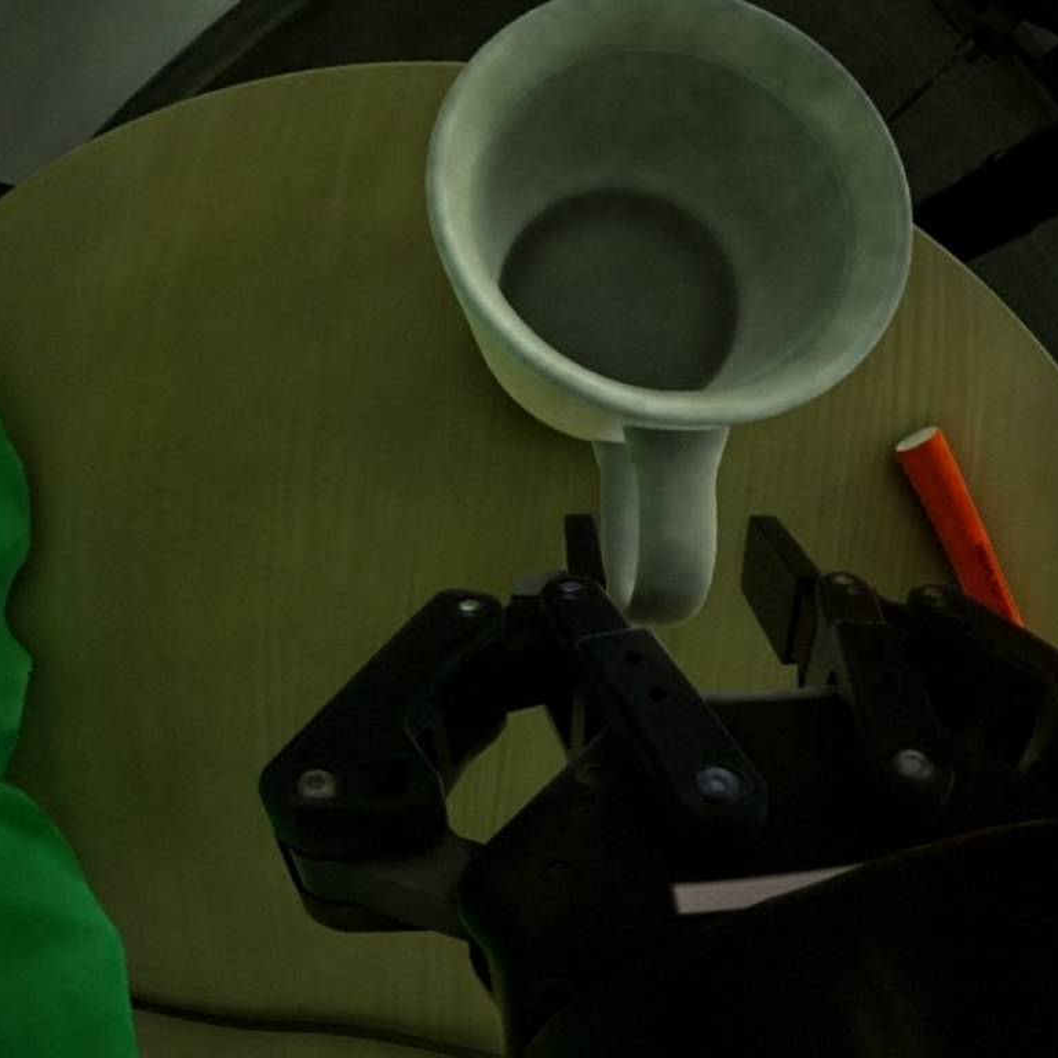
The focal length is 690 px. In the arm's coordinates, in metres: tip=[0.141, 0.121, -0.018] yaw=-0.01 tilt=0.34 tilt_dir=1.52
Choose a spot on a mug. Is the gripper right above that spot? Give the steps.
Mug: at (692, 212)
Spot straight below the gripper: (638, 529)
Error right in the image: about 0.013 m
Error up in the image: about 0.098 m
Image right, in the arm's axes = (cos(yaw), sin(yaw)) = (cos(-0.01), sin(-0.01)) = (1.000, -0.010)
Image up, in the arm's axes = (-sin(yaw), cos(yaw)) = (0.010, 1.000)
Move = error right * image right + error up * image up = 0.013 * (1.000, -0.010) + 0.098 * (0.010, 1.000) = (0.014, 0.098) m
New position = tip + move = (0.141, 0.121) + (0.014, 0.098) = (0.155, 0.219) m
Distance to move = sqrt(0.014^2 + 0.098^2) = 0.099 m
Lined up (within 0.02 m)? 0.099 >= 0.02, so no
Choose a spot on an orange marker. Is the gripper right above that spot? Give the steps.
Orange marker: at (945, 496)
Spot straight below the gripper: (638, 529)
Error right in the image: about 0.107 m
Error up in the image: about 0.013 m
Image right, in the arm's axes = (cos(yaw), sin(yaw)) = (cos(-0.01), sin(-0.01)) = (1.000, -0.010)
Image up, in the arm's axes = (-sin(yaw), cos(yaw)) = (0.010, 1.000)
Move = error right * image right + error up * image up = 0.107 * (1.000, -0.010) + 0.013 * (0.010, 1.000) = (0.107, 0.012) m
New position = tip + move = (0.141, 0.121) + (0.107, 0.012) = (0.248, 0.133) m
Distance to move = sqrt(0.107^2 + 0.012^2) = 0.108 m
Lined up (within 0.02 m)? 0.108 >= 0.02, so no
